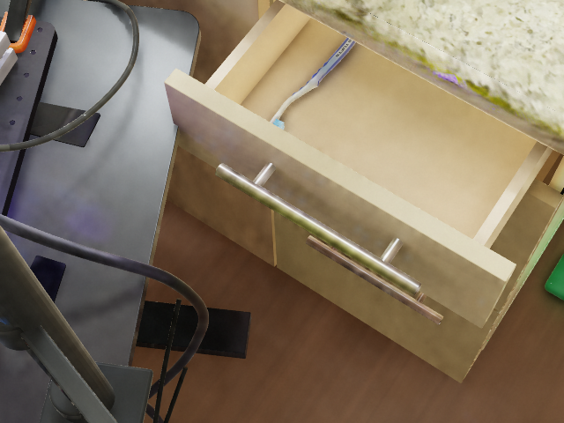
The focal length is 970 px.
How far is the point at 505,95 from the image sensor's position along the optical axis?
0.752 metres

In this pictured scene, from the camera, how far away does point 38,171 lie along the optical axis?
859mm

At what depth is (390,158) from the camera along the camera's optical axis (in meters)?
0.888

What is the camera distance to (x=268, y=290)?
61.80 inches

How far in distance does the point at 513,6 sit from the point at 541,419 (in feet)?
2.830

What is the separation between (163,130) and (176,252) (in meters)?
0.743

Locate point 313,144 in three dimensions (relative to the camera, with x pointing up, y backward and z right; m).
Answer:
(0.062, -0.896, 0.029)

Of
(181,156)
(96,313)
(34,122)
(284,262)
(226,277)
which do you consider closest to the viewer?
(96,313)

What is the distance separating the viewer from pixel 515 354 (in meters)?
1.516

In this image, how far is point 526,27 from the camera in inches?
30.56

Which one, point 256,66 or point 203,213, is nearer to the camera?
point 256,66

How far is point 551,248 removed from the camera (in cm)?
159.3

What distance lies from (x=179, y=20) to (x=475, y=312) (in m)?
0.389

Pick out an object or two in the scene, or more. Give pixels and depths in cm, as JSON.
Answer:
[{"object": "cord", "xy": [88, 113], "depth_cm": 83.0}]

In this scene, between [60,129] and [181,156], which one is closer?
[60,129]

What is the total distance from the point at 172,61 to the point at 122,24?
0.066 metres

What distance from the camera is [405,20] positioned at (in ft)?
2.564

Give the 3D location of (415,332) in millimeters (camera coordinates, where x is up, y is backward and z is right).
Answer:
(-169, -1354, 186)
